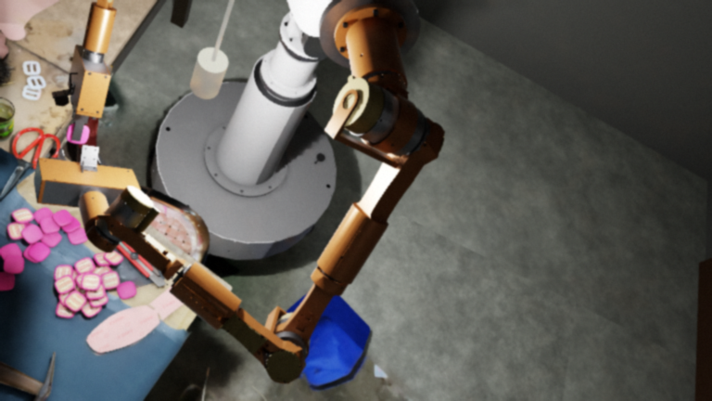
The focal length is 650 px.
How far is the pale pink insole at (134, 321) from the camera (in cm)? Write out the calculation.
Actual size: about 7.6 cm
Edges: (127, 308), (142, 337)
Apparent size = sqrt((142 - 127)^2 + (337 - 308)^2) = 33 px
Depth = focal length * actual size / apparent size = 650 * 7.6 / 33 = 149.7 cm
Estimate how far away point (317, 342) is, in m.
2.032
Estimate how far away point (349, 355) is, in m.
2.095
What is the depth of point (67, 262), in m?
1.468
